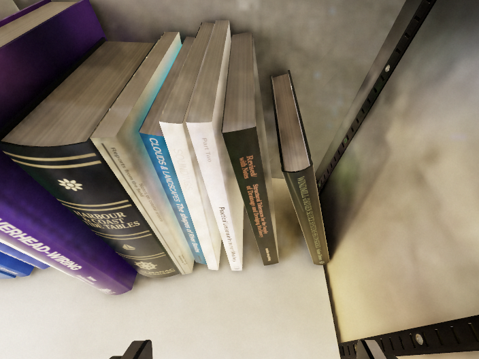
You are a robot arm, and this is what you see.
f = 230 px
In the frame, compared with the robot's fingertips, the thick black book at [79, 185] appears higher.
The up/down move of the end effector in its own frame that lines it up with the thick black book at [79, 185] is 2.6 inches up.
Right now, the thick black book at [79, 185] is 5.6 inches from the gripper tips.
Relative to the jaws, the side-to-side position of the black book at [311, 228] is 2.1 inches to the right.
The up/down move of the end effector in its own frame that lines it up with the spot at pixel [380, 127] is 4.5 inches up.
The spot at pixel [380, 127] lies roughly 9.1 inches from the fingertips.
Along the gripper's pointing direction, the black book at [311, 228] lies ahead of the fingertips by 5.3 inches.
